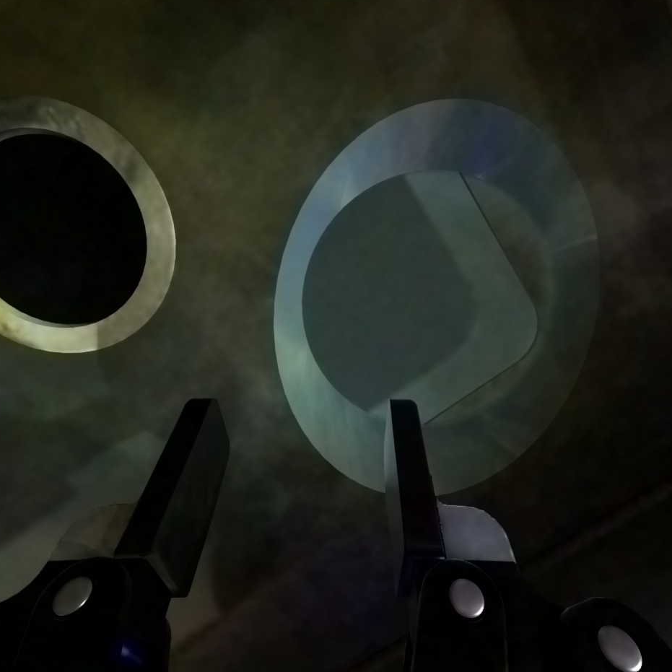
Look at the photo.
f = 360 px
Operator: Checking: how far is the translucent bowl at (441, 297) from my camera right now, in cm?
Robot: 16.5 centimeters
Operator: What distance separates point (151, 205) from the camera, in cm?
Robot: 15.6 centimeters
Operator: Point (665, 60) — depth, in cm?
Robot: 14.7 centimeters
